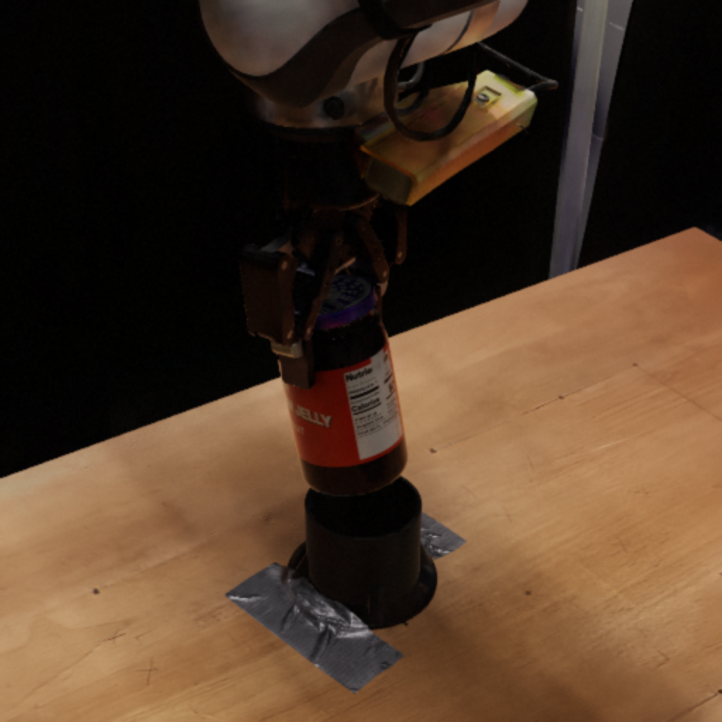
[request] The jar at (351, 411) vs the point at (643, 381): is the first one nearer the camera? Answer yes or no.
[reply] yes
[request] Judging from the image, how far is the point at (607, 78) from the jar at (351, 411) in inches? Roughly is fine. Tell me briefly.
[reply] About 74 inches, straight-line.
[request] The point at (236, 380) is how far from the black round holder at (361, 571) in inches? Roughly is fine. Answer in a sentence.
[reply] That's roughly 25 inches.
[request] Work out how much farther the point at (536, 296) lies from the camera than the point at (444, 51) does. Give it in inches. Roughly is fine. Tell me briefly.
[reply] By about 24 inches.
[request] In this picture, how far from the camera is the black round holder at (361, 571) in inches? Roughly is fine. Tell me briefly.
[reply] 38 inches from the camera.
[request] Give me the range from the camera to the point at (2, 700). Give it in inches. Roughly is fine. Tell me briefly.
[reply] 36 inches from the camera.
[request] i need the depth for the point at (607, 78)
Give it in inches. Roughly is fine. Answer in a sentence.
[reply] The depth is 104 inches.
